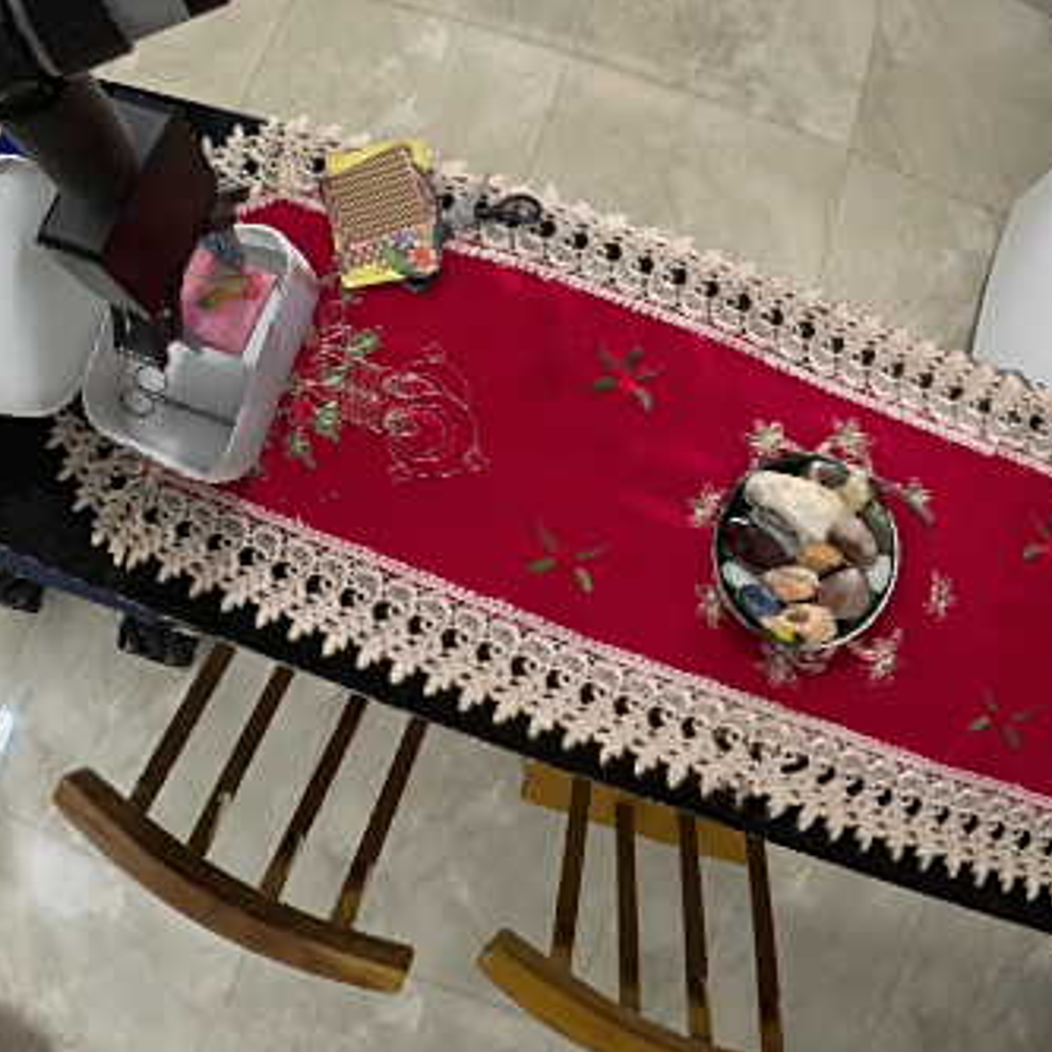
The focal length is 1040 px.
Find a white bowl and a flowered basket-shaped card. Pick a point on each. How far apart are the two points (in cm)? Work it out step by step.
White bowl: pixel (731, 507), depth ≈ 73.6 cm
Flowered basket-shaped card: pixel (386, 191), depth ≈ 79.0 cm
Offset across the image ≈ 35.3 cm
Depth offset = 79.0 - 73.6 = 5.4 cm
Straight-line distance = √(offset across the image² + depth offset²) = √(35.3² + 5.4²) = 35.7 cm
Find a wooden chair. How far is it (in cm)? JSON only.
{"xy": [86, 800], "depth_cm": 91.3}
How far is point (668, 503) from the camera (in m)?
0.746
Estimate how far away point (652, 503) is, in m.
0.747
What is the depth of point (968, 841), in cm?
69.1
